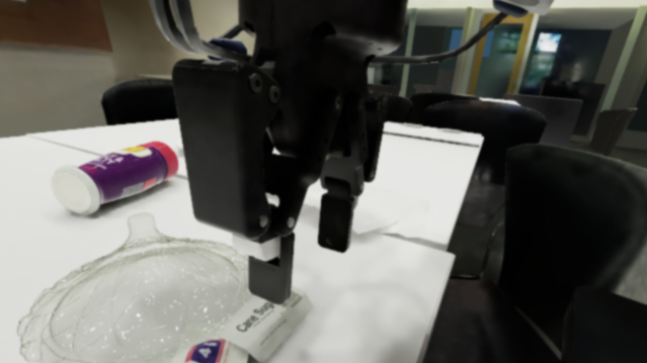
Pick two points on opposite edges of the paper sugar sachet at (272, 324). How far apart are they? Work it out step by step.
Real span ≈ 3.2 cm
Edge pixels: (248, 302), (286, 337)
Span in the image = √((286 − 248)² + (337 − 302)²) = 52 px
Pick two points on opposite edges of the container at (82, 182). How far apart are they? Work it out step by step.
Real span ≈ 4.7 cm
Edge pixels: (103, 155), (116, 199)
Span in the image = √((116 − 103)² + (199 − 155)²) = 46 px
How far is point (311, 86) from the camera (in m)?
0.131
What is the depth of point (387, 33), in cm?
12.8
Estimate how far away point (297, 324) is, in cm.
19.5
